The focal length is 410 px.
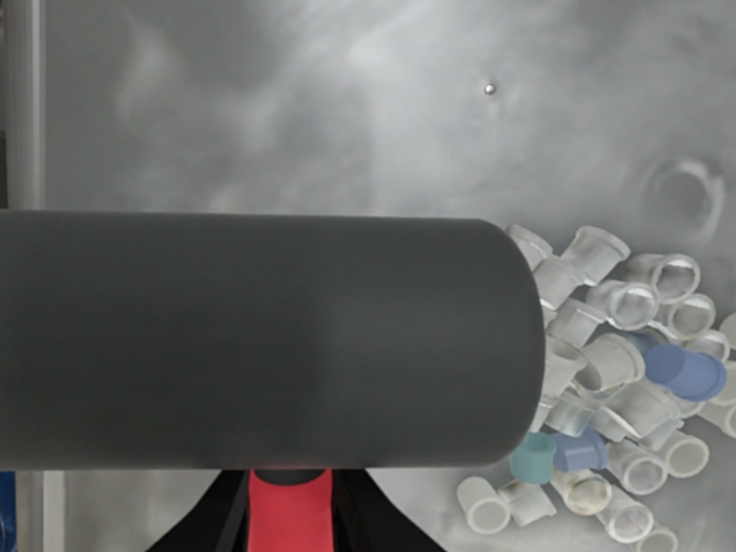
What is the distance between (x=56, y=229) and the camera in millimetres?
62

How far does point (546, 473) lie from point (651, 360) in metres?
0.064

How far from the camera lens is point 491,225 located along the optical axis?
8.3 cm

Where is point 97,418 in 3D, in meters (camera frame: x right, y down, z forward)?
(-0.042, 0.022, 0.056)

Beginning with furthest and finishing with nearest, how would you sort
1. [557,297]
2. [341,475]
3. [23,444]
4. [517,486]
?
[517,486] > [557,297] > [341,475] > [23,444]

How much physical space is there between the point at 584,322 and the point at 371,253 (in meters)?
0.142

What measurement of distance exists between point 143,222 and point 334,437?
0.050 meters

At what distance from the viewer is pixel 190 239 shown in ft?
0.216

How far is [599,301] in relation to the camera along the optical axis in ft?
0.633

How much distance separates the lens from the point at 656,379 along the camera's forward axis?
0.592 ft

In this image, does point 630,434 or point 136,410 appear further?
point 630,434

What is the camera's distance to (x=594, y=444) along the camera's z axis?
0.647 ft

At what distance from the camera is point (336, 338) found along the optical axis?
0.063 m

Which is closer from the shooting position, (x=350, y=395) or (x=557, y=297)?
(x=350, y=395)

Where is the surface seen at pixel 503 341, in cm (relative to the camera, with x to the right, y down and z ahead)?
(2.0, 1.1, 6.9)

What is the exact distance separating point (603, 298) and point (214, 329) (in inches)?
6.97

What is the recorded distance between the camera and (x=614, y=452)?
21.2 centimetres
